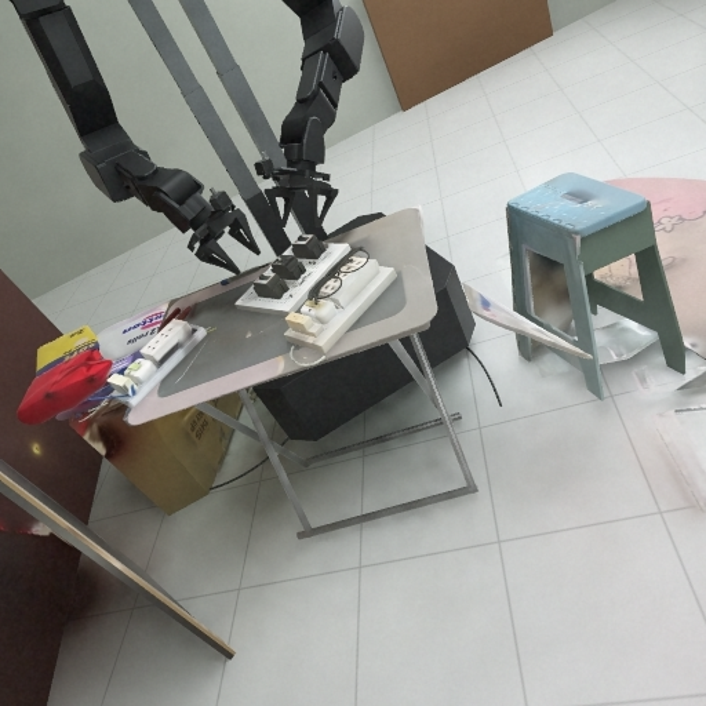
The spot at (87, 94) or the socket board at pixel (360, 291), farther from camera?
The spot at (87, 94).

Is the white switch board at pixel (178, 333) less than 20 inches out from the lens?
No.

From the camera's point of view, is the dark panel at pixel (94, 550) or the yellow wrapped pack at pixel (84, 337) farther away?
The yellow wrapped pack.

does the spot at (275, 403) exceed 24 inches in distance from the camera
Yes.

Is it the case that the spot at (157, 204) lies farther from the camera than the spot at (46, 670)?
No.

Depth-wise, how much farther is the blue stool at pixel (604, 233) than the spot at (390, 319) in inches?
6.4 inches.

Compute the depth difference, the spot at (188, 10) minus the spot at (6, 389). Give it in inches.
-18.4 inches.

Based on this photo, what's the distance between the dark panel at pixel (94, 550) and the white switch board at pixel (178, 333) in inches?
15.9 inches.

